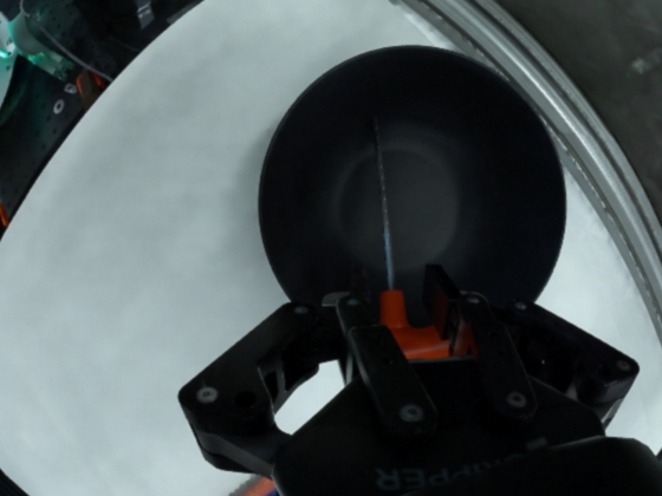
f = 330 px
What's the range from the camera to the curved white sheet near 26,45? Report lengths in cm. Approximately 21.0 cm.
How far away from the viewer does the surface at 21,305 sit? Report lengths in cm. I'd say 20.7 cm.
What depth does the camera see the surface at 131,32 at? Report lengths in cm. That's 28.3 cm.
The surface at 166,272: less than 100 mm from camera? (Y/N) N
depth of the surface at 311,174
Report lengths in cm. The depth is 20.5 cm.
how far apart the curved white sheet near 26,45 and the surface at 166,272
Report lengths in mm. Straight line: 350 mm.
